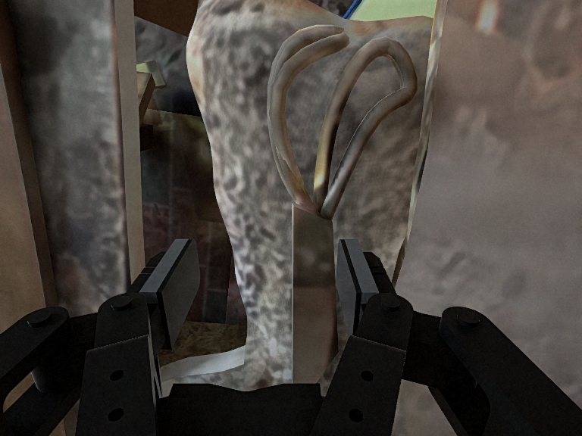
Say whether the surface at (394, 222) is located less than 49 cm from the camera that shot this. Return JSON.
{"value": true}
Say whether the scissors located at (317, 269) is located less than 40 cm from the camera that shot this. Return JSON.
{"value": true}
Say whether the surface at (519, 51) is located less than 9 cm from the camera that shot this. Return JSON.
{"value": false}
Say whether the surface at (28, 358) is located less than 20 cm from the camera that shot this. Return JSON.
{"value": true}
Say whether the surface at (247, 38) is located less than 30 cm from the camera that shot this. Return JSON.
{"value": true}
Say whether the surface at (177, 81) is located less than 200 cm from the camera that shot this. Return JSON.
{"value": true}
